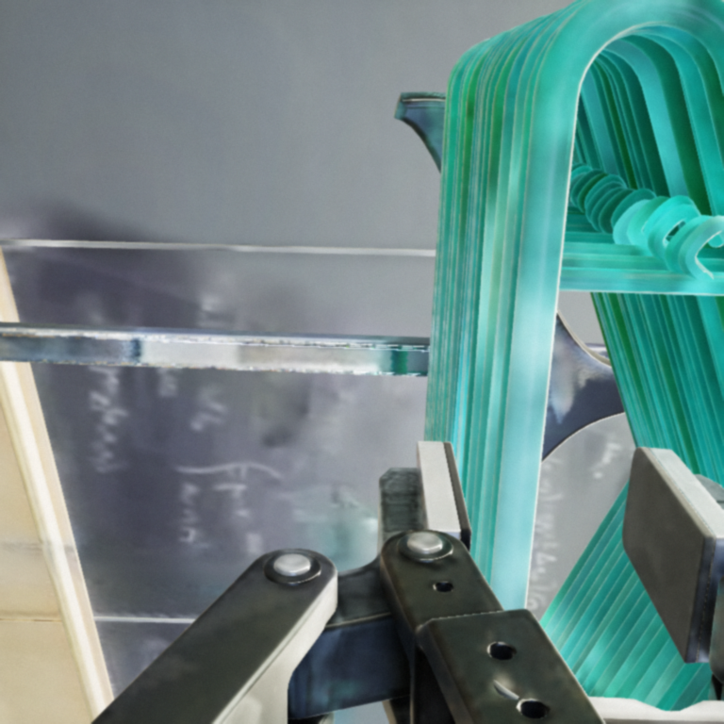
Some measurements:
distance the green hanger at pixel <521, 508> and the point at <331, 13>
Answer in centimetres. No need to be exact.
125cm
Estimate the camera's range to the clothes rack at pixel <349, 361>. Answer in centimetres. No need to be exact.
64cm
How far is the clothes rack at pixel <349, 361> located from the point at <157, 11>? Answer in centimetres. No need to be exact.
92cm
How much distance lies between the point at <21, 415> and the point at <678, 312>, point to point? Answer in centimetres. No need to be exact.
166cm
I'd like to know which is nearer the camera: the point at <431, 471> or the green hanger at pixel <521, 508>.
The point at <431, 471>
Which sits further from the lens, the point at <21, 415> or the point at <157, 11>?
The point at <21, 415>
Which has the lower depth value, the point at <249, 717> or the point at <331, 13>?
The point at <249, 717>
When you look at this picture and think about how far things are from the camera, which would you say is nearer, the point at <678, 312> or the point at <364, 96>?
The point at <678, 312>
